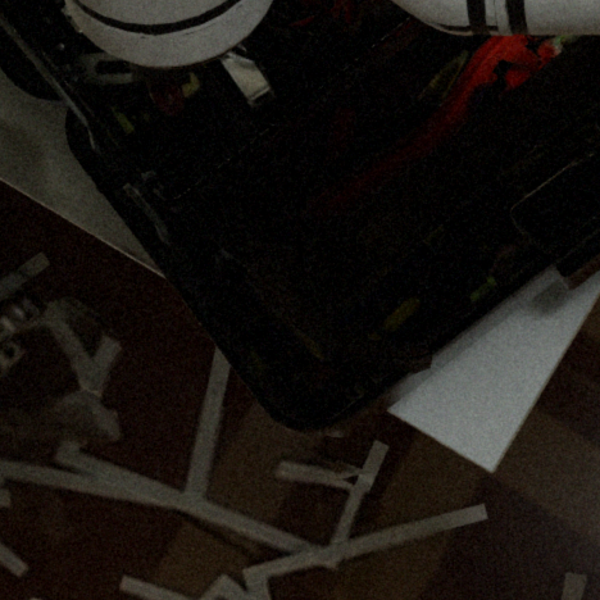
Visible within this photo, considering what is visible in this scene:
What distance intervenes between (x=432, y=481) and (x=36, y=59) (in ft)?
3.046

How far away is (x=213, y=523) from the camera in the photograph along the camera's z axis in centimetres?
232.0

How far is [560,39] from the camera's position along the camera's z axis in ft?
4.883

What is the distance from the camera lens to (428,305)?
1455 millimetres

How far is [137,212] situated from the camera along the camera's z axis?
1.482 metres

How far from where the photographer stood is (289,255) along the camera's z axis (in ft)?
4.677

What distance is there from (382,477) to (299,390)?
814 mm

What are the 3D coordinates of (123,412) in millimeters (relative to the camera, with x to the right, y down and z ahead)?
(-123, 78, 2333)

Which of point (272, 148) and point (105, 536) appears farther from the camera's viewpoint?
point (105, 536)

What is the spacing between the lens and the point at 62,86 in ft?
4.704

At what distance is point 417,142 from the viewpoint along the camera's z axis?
57.59 inches

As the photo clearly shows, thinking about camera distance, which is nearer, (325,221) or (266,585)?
(325,221)

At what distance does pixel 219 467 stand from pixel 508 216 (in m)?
0.852

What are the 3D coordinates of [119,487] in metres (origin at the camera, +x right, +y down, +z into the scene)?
(-0.125, 0.131, 2.325)

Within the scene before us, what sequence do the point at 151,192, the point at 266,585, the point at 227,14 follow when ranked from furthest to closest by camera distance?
the point at 266,585 > the point at 151,192 > the point at 227,14

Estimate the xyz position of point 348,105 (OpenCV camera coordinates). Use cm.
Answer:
(2.2, -8.8, 151.0)

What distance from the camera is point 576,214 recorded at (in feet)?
4.758

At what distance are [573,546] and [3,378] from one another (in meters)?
0.416

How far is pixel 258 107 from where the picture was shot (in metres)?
1.443

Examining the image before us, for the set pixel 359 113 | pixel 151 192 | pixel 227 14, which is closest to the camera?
pixel 227 14

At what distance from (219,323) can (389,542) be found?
0.862m

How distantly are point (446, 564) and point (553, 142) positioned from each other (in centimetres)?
86.7

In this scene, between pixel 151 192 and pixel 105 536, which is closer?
pixel 151 192
